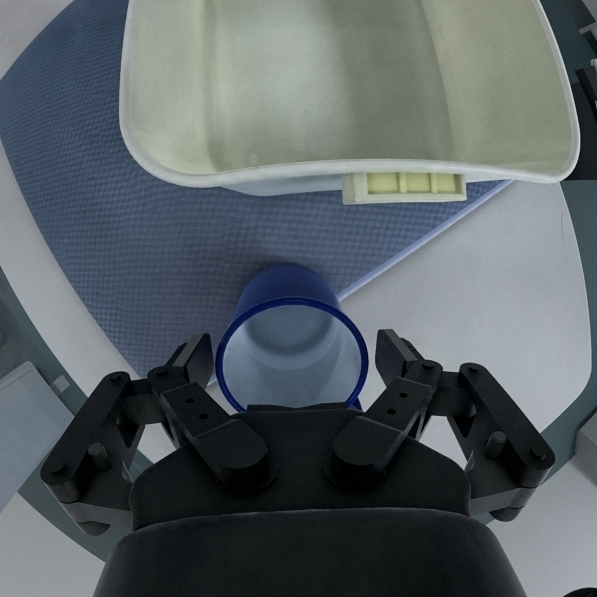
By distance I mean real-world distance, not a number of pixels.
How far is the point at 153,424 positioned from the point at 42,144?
11.87 inches

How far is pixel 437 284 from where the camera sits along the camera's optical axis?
9.46 inches

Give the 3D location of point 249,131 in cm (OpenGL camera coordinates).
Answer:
(-3.4, 11.6, -18.0)

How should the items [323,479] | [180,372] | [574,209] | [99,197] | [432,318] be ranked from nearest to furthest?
[323,479] → [180,372] → [99,197] → [432,318] → [574,209]

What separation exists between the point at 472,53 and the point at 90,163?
0.298m

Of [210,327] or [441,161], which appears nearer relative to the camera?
[441,161]

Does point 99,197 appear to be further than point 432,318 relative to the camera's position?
No

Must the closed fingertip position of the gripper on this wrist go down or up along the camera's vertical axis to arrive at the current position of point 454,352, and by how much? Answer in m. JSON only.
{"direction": "down", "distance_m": 0.029}

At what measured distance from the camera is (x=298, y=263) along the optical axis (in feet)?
0.688

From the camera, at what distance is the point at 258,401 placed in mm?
155

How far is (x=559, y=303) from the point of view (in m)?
0.253

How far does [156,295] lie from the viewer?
0.211 m

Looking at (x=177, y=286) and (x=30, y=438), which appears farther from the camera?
(x=30, y=438)

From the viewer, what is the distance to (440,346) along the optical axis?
0.842ft

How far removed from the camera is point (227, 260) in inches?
8.14

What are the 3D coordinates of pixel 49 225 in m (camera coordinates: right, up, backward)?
(-0.220, 0.064, -0.190)

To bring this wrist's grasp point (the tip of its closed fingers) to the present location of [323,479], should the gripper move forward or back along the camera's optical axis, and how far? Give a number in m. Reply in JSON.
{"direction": "back", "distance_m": 0.095}

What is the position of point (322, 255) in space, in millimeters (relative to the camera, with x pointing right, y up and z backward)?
(17, 31, -209)

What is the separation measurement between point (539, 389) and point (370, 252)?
0.314 meters

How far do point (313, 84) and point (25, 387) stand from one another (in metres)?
1.319

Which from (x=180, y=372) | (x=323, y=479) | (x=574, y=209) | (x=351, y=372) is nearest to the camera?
(x=323, y=479)

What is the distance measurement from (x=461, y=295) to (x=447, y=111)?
0.528 ft

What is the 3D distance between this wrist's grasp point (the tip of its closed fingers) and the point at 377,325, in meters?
0.118

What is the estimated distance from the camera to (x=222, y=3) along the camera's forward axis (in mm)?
146

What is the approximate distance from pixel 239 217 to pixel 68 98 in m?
0.204

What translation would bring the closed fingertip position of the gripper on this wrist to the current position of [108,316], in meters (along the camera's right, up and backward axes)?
(-0.158, 0.008, -0.061)

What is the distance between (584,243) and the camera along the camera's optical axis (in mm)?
1009
